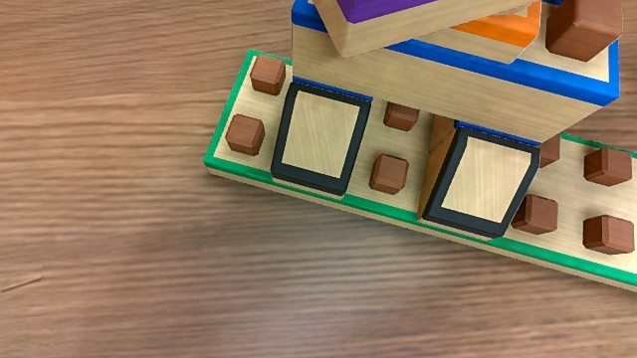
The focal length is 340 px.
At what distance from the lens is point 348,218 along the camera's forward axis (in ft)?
0.53

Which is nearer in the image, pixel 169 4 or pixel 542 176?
pixel 542 176

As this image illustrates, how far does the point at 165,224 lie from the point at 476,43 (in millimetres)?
142

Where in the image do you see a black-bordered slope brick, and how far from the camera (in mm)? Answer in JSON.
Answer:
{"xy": [482, 189], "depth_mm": 125}

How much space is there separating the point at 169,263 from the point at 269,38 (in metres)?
0.13

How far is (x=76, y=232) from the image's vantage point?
0.497 feet

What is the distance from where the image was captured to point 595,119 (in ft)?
0.61

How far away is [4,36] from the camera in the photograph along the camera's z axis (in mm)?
179

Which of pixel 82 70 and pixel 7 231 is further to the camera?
pixel 82 70

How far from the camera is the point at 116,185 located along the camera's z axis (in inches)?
6.25

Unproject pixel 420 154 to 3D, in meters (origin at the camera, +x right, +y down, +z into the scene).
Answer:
(0.047, -0.011, 0.154)

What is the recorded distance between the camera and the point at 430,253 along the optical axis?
15.8 cm

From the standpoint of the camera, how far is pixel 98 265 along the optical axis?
0.15 m

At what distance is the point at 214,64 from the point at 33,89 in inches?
3.58

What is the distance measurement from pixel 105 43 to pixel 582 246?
0.25 m

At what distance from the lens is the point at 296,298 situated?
0.15 meters

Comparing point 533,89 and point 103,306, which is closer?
point 533,89

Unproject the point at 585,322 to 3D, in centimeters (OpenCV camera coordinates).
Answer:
(12.1, 6.5, 15.3)

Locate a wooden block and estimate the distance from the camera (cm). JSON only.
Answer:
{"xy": [443, 123], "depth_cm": 14.2}
